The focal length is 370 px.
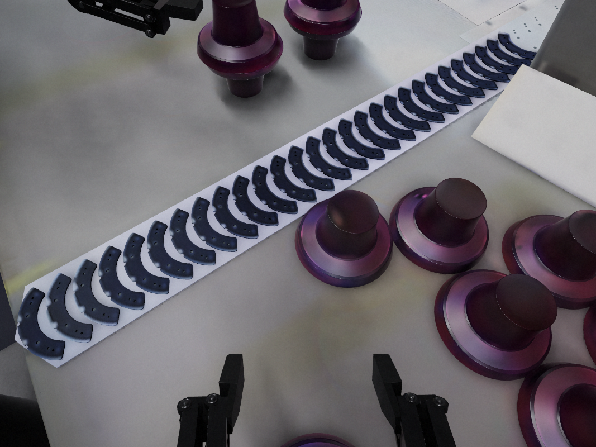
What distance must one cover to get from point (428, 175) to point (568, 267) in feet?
0.41

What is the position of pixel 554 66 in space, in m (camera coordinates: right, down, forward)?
(0.204, -0.126, 0.304)

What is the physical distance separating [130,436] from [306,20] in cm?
36.9

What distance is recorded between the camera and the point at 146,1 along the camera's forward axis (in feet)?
0.73

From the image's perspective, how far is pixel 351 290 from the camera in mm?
281

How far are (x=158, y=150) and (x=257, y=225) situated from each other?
126mm

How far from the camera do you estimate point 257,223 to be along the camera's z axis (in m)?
0.30

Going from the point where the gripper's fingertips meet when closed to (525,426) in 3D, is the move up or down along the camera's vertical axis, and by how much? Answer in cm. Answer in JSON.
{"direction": "down", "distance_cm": 5.7}

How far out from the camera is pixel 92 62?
0.40 m

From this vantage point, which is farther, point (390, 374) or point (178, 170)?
point (178, 170)

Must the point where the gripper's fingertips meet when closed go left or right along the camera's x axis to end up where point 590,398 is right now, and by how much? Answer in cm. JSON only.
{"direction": "right", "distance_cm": 16.2}

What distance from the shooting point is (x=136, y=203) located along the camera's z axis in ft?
1.03

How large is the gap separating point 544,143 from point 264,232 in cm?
25.4

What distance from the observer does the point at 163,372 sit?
0.810 feet

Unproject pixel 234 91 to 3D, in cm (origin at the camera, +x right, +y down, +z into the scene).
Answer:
(-6.5, -13.4, 37.7)

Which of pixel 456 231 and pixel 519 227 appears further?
pixel 519 227

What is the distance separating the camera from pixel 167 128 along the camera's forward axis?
14.07 inches

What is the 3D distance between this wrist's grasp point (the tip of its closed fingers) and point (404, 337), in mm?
115

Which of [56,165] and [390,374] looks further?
[56,165]

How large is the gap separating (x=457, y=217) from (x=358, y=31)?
0.956 feet

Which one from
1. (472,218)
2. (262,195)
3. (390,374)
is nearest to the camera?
(390,374)

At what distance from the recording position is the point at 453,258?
284mm

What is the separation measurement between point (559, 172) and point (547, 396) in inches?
7.59

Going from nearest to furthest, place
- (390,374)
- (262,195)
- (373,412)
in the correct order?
(390,374) → (373,412) → (262,195)

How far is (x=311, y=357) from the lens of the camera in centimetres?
25.6

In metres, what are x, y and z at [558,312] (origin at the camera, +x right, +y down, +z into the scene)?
(0.190, 0.065, 0.279)

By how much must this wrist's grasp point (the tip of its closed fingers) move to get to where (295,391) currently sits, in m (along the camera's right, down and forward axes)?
(-0.006, 0.042, 0.070)
